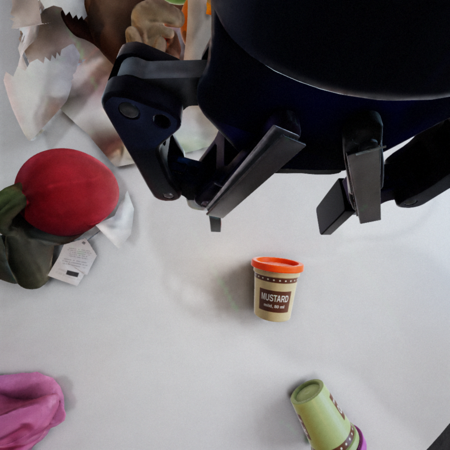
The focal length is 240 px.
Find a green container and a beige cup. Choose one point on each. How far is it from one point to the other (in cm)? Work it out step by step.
Green container: at (313, 419), depth: about 21.5 cm
Beige cup: at (277, 294), depth: about 22.3 cm
Offset in the image plane: about 11.4 cm
Depth offset = 22.3 - 21.5 = 0.8 cm
Straight-line distance = sqrt(offset in the image plane^2 + depth offset^2) = sqrt(11.4^2 + 0.8^2) = 11.4 cm
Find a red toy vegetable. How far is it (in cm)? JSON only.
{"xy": [39, 215], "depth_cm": 19.2}
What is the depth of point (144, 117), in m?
0.075
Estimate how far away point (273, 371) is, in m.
0.255
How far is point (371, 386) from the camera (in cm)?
25.6
